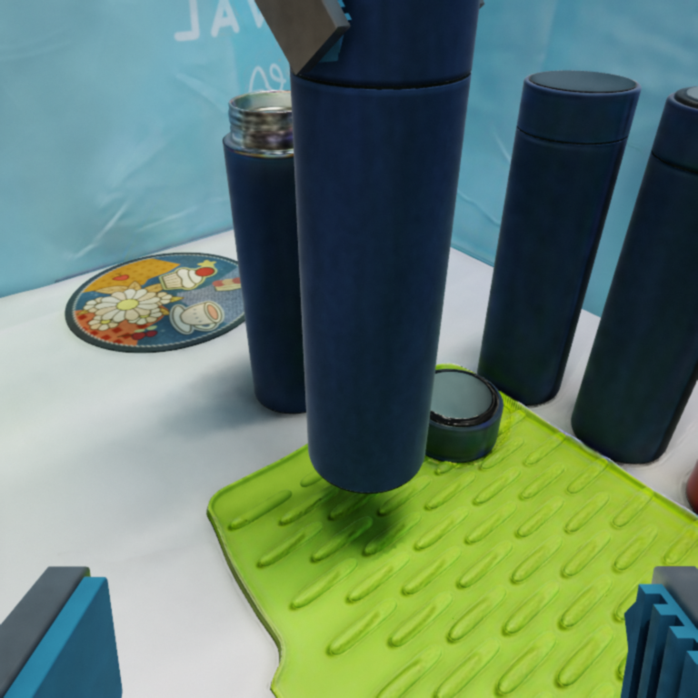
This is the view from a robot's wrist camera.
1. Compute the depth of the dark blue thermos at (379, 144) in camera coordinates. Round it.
19cm
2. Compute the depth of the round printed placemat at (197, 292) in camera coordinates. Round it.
56cm
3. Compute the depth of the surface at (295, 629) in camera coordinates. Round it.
29cm
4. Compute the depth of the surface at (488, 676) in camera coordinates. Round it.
27cm
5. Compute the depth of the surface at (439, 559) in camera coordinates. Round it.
32cm
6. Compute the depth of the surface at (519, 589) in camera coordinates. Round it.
31cm
